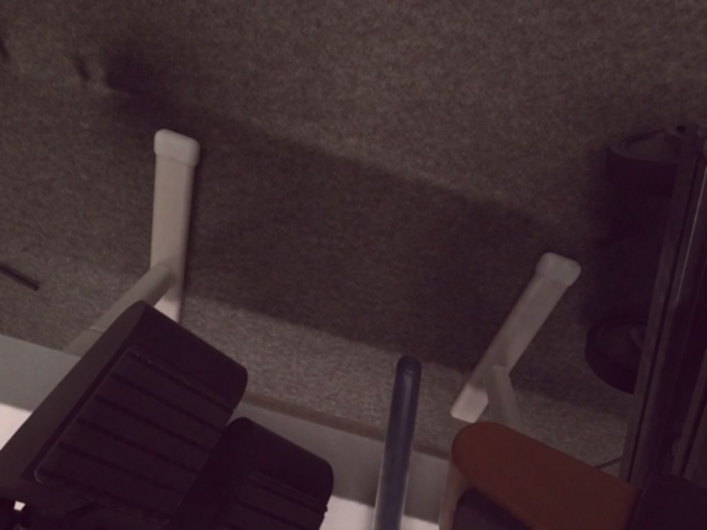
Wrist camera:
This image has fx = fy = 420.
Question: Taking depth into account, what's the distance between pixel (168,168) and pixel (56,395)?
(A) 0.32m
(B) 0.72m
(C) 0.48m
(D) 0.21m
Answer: B

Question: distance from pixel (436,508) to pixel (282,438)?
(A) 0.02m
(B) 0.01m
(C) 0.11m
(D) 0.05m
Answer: D

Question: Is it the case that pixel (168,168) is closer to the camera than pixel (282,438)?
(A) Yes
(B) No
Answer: B

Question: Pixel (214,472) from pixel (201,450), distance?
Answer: 0.01m.

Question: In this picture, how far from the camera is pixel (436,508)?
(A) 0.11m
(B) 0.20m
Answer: A

